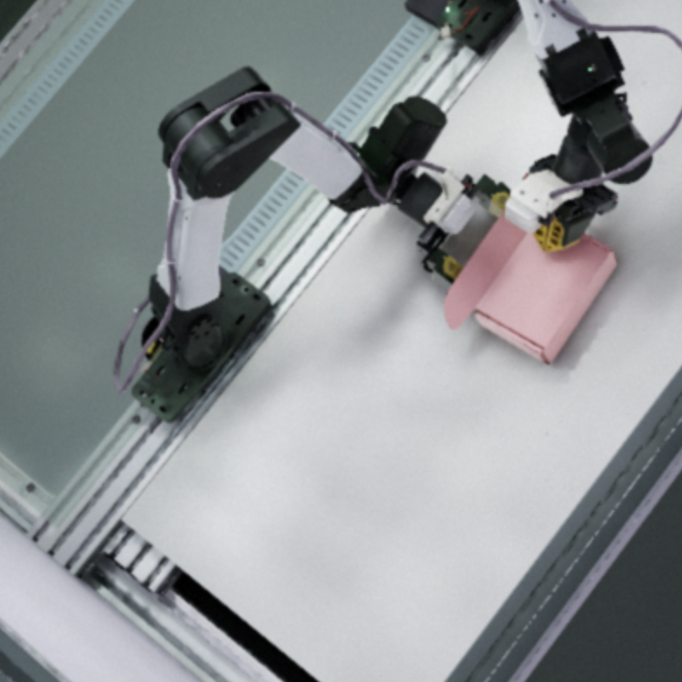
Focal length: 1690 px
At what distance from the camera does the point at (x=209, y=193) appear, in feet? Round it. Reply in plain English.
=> The depth is 6 feet.
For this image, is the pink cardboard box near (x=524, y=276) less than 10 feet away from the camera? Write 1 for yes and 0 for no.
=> 1
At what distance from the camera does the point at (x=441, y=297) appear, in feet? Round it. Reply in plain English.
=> 7 feet from the camera.
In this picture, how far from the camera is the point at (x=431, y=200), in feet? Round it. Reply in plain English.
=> 7 feet, roughly.
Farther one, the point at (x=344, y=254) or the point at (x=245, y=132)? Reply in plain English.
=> The point at (x=344, y=254), it's more distant.
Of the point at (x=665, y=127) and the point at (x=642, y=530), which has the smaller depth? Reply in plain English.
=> The nearer one is the point at (x=642, y=530).
